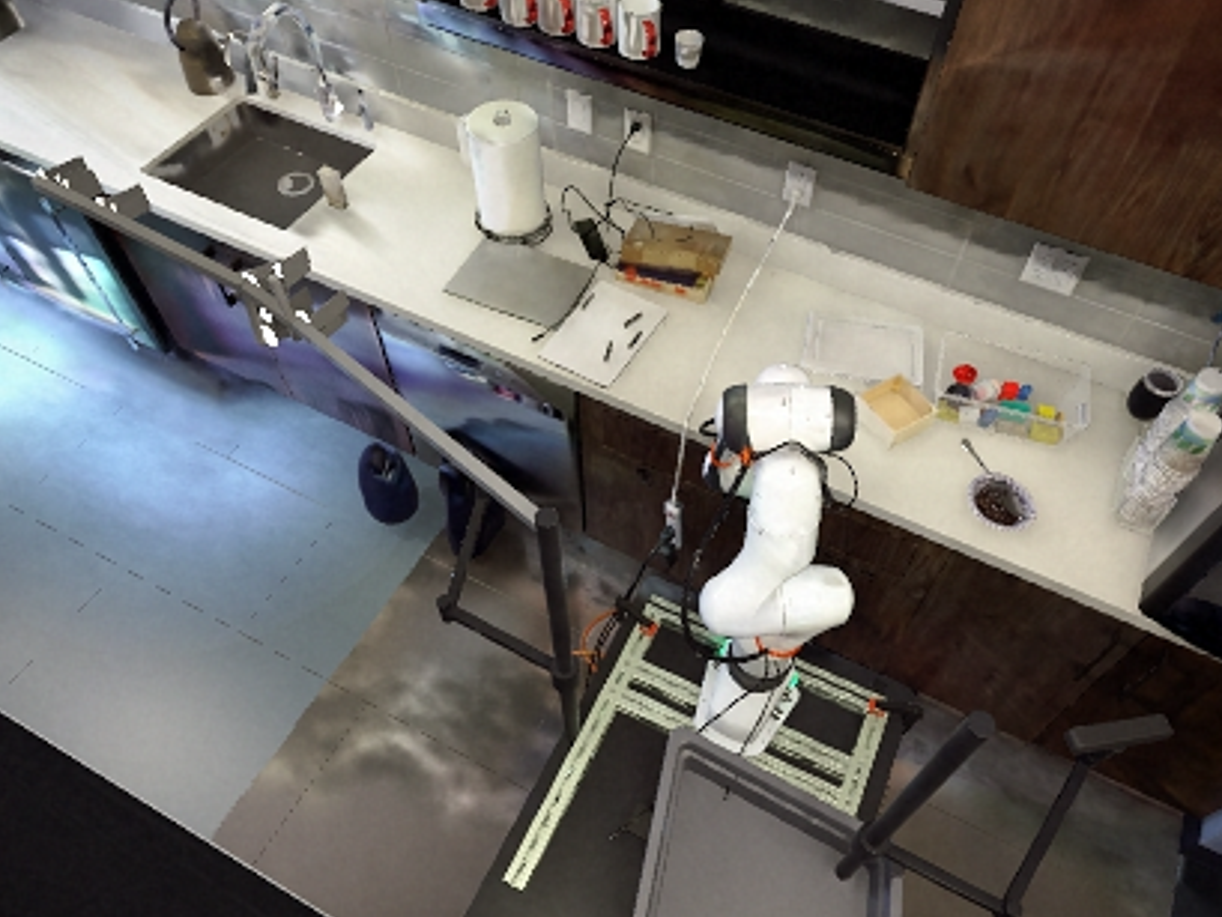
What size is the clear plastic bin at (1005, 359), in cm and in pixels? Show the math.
Actual size ≈ 34.7 cm
Edges: (935, 373), (1090, 410)
Apparent size = √((1090 − 935)² + (410 − 373)²) = 159 px
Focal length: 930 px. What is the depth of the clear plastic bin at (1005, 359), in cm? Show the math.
Depth = focal length × actual size / apparent size = 930 × 34.7 / 159 = 203.0 cm
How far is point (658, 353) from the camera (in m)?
2.25
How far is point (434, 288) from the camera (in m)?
2.35
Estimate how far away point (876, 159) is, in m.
1.71
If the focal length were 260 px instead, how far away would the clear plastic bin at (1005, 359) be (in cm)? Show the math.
Depth = focal length × actual size / apparent size = 260 × 34.7 / 159 = 56.7 cm
